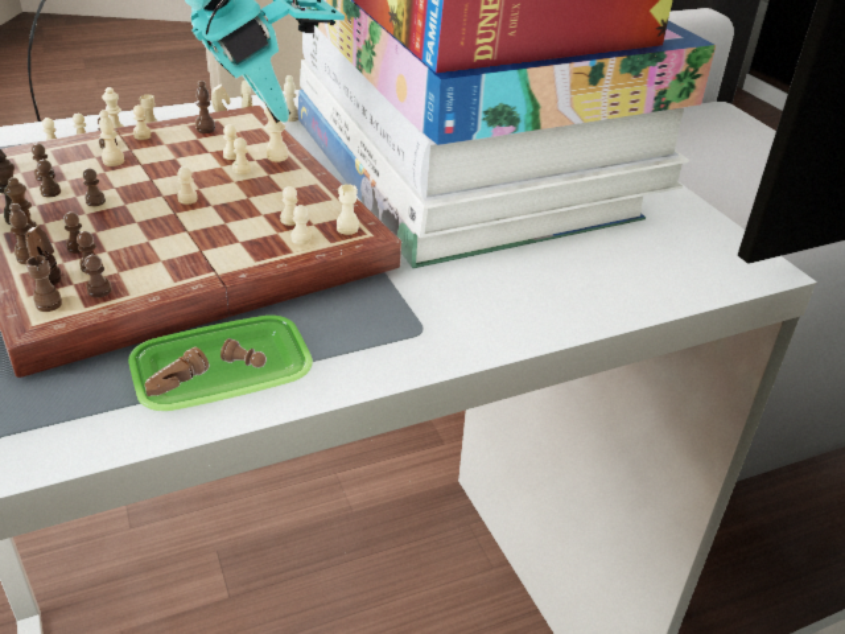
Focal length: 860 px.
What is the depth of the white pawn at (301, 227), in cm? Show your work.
Actual size ≈ 3.0 cm
Endpoints: (301, 205), (301, 244)
Size in pixels = 244 - 205 = 39 px
Distance = focal length × actual size / size in pixels = 860 × 3.0 / 39 = 66.2 cm
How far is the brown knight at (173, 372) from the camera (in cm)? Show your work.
Actual size ≈ 4.3 cm
Endpoints: (145, 388), (205, 356)
Size in pixels = √((205 - 145)² + (388 - 356)²) = 68 px
Distance = focal length × actual size / size in pixels = 860 × 4.3 / 68 = 54.4 cm
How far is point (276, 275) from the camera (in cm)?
62.0
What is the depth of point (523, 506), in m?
1.265
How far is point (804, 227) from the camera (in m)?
0.677
